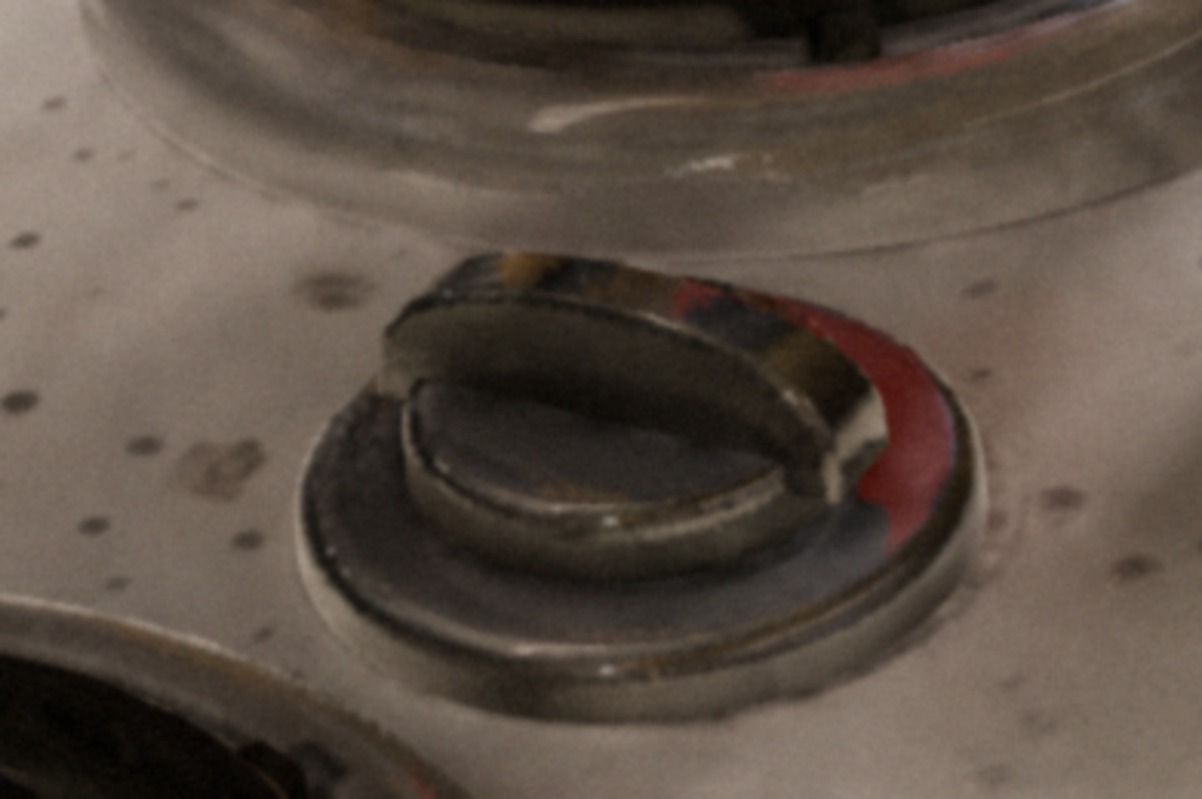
Check the length of the hob knob at pixel (x=739, y=428). Roughly is fine.
Answer:
4 cm
Tell me the distance from the camera to the hob knob at pixel (x=739, y=428). Roughly is fine.
Answer:
31 cm
With the gripper opened to 4.6 cm, will the hob knob at pixel (x=739, y=428) fit between the fingers?
Answer:
yes
